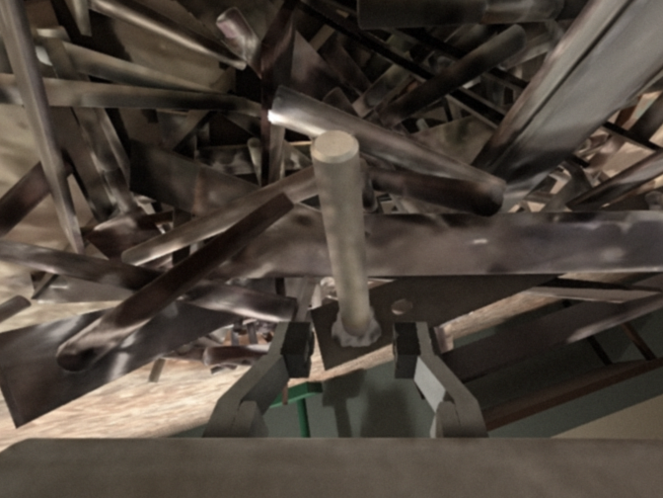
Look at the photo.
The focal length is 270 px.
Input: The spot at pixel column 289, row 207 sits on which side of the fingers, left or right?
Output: left
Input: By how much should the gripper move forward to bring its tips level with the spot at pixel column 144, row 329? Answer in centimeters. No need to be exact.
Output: 4 cm
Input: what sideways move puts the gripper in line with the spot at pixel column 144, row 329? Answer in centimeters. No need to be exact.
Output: left by 16 cm
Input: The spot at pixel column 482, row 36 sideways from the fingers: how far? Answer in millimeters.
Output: right by 81 mm
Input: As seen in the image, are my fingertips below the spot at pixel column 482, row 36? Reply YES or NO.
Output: YES
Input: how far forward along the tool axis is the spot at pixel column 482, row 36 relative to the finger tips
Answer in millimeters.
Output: 130 mm
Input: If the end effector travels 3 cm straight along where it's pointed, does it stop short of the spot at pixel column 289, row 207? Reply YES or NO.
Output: YES
